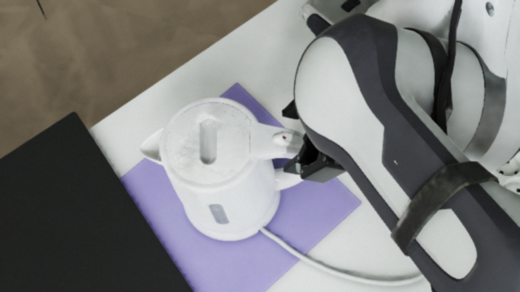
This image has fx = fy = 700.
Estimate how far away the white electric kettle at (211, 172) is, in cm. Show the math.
Real size ≈ 14.1 cm
Edges: (180, 200), (265, 124)
Apparent size = sqrt((265 - 180)^2 + (200 - 124)^2) = 114 px
Depth = focal length * real size / apparent size = 700 * 14.1 / 114 = 86.6 cm
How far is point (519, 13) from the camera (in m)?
0.498
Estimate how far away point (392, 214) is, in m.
0.417
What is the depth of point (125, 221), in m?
0.966
